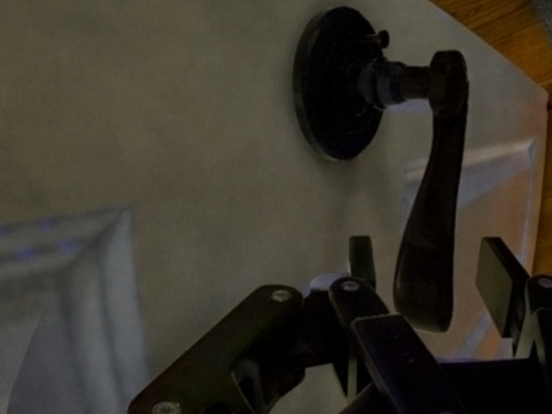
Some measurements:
Tell me: the spot at x=155, y=165 or the spot at x=385, y=405, which is nearer the camera?

the spot at x=385, y=405

What's the depth to the spot at x=13, y=242?

roughly 9.5 cm

What depth would a depth sensor at the camera report for the spot at x=304, y=386?

roughly 19.5 cm

What's the camera's distance to the spot at x=223, y=311?

roughly 14.9 cm

